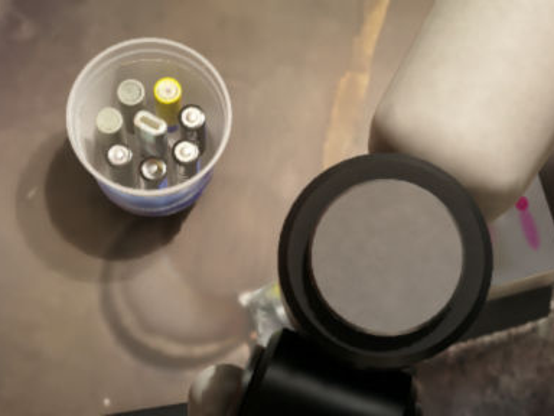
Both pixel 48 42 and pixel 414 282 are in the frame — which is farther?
pixel 48 42

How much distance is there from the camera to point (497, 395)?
83.1 cm

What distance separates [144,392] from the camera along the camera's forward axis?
824 mm

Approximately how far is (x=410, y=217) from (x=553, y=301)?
15.65 inches

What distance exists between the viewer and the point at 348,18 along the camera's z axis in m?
0.883

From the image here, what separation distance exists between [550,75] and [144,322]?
399 mm

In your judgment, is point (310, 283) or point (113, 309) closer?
point (310, 283)

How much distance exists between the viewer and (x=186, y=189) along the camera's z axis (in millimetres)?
805

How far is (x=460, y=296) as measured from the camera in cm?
46.6

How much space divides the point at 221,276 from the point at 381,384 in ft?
1.154

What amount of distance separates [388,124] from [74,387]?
38.4cm

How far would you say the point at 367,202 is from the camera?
46.6 cm

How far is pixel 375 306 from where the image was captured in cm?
46.2

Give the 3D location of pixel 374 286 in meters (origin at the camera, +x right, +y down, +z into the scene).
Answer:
(0.028, 0.023, 0.463)

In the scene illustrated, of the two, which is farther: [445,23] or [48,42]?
[48,42]

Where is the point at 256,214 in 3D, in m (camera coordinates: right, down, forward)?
(-0.011, 0.003, 0.852)

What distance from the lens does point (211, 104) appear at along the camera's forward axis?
2.714 ft

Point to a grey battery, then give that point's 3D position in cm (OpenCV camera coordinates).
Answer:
(119,153), at (-8.0, -2.7, 80.3)
